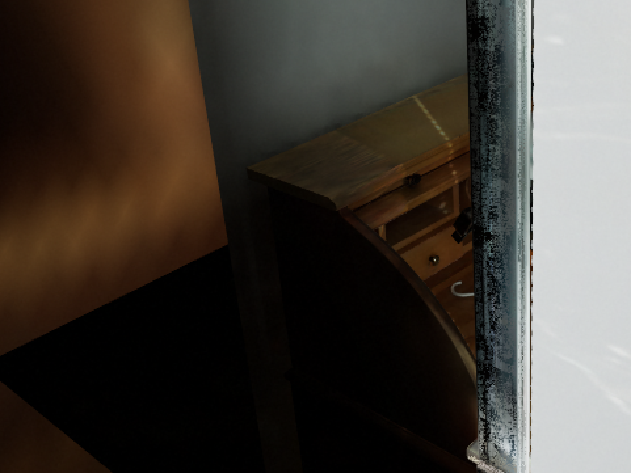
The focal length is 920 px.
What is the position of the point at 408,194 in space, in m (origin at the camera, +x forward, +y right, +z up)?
(1.602, 0.163, 0.073)

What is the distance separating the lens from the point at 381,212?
1.555m

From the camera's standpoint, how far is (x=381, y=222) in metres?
1.550

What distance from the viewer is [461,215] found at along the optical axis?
1.594 m

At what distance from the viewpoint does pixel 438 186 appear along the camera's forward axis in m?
1.634

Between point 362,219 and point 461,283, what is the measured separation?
21.72 inches

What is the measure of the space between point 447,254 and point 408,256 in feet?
0.393

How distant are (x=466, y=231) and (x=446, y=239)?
15.0 centimetres

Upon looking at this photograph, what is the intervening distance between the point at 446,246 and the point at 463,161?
0.178m

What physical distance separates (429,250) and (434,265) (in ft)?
0.096

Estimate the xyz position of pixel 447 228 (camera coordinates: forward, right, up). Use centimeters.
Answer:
(176.0, 25.5, 1.5)

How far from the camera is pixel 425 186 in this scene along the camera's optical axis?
162.5 cm

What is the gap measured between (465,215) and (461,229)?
0.041 m

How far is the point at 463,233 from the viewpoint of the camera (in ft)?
5.310

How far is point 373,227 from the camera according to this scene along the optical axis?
153.9 centimetres

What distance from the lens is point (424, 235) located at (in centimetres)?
174.2

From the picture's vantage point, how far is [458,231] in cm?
162.7

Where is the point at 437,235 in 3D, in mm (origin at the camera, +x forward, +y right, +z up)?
(1743, 232, 2)
